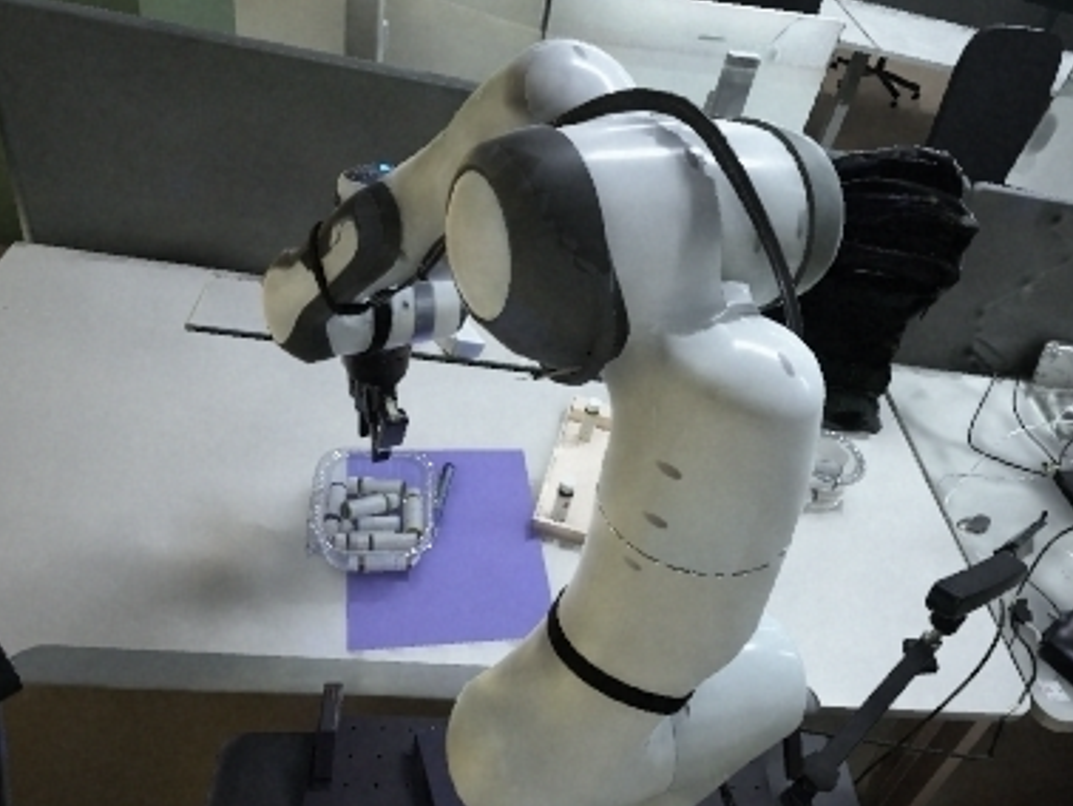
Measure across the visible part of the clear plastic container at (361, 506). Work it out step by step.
Physical size ≈ 16.5 cm
Opposite edges: (309, 508), (442, 508)
Size in the image = 442 - 309 = 133 px
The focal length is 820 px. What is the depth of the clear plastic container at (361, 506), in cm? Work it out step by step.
Depth = focal length × physical size / size in the image = 820 × 16.5 / 133 = 101.7 cm
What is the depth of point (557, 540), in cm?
116.1
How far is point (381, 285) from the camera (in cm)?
58.9
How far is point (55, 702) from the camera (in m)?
1.530
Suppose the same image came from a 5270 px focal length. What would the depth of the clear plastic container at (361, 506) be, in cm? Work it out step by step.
Depth = focal length × physical size / size in the image = 5270 × 16.5 / 133 = 653.8 cm
